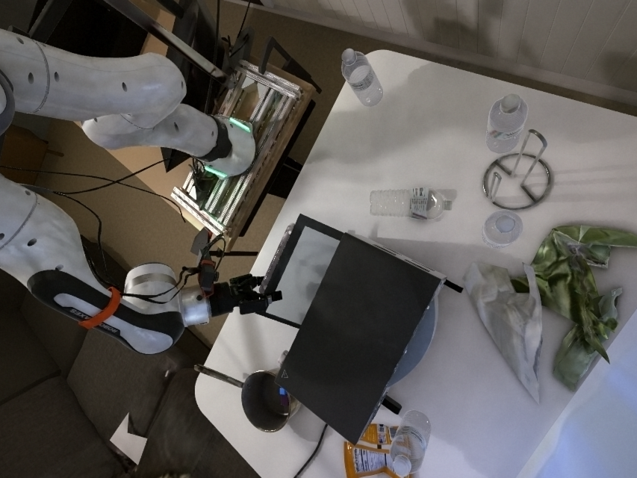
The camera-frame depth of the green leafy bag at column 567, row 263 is 61 cm.
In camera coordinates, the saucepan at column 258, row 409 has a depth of 90 cm.
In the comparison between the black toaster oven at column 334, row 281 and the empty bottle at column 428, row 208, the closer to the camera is the black toaster oven.
